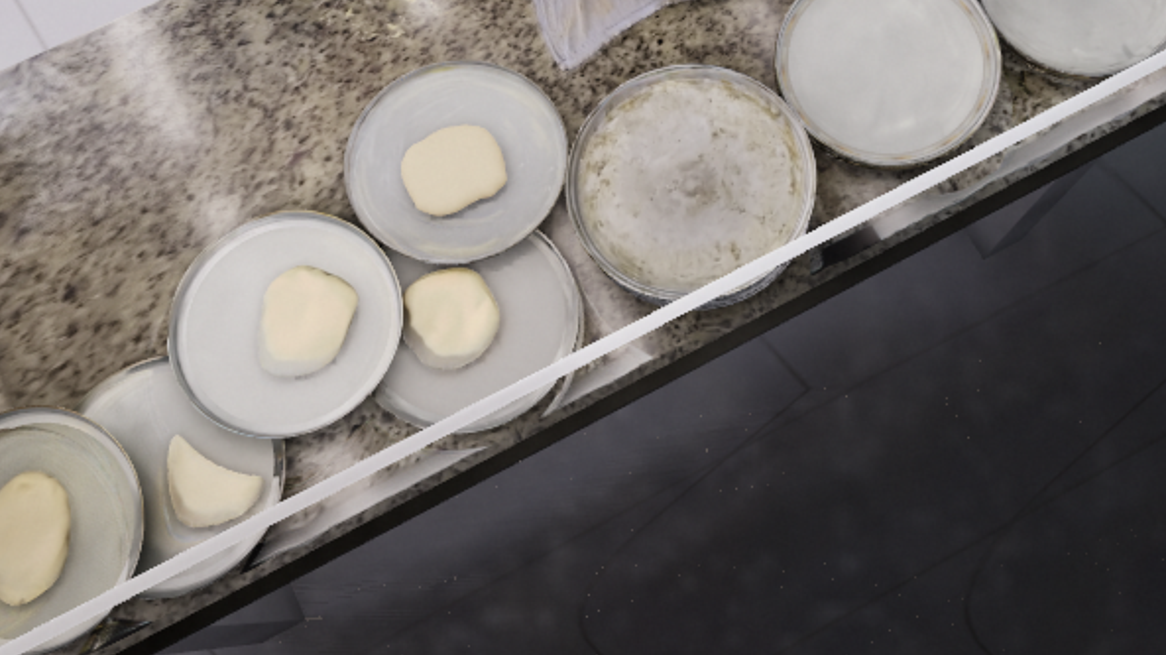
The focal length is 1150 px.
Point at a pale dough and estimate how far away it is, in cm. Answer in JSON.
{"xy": [431, 174], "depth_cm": 175.2}
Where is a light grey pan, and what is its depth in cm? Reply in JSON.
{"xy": [270, 404], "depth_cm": 167.7}
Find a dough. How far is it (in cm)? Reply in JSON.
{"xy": [20, 551], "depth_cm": 161.6}
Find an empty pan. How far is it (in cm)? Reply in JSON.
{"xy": [691, 219], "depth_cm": 169.2}
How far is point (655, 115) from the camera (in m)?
1.738
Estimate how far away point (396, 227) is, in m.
1.748
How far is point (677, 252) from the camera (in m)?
1.679
